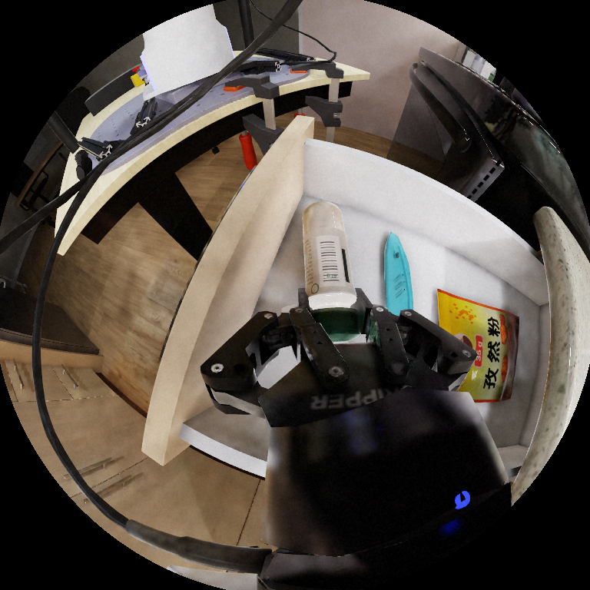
the small spice jar near (321, 217) camera depth	0.160 metres
camera-to-point (419, 280) distance	0.194 metres
farther object (point (296, 138) | point (417, 306))	Point (417, 306)
